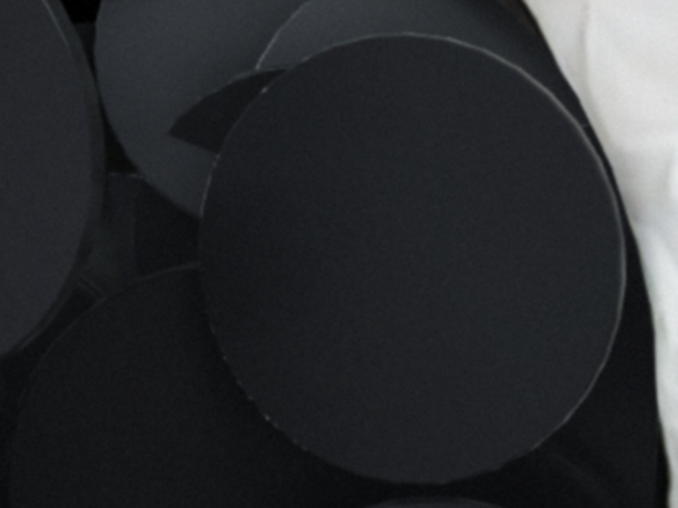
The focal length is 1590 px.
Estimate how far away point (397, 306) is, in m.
0.266
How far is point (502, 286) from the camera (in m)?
0.259
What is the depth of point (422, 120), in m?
0.261
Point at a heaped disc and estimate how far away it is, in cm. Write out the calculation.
Pixel: (422, 249)
Opposite edges: (266, 86), (556, 429)
Apparent size = sqrt((556 - 266)^2 + (429 - 86)^2) = 449 px
Actual size: about 7.6 cm
Depth = focal length * actual size / apparent size = 1590 * 7.6 / 449 = 26.9 cm
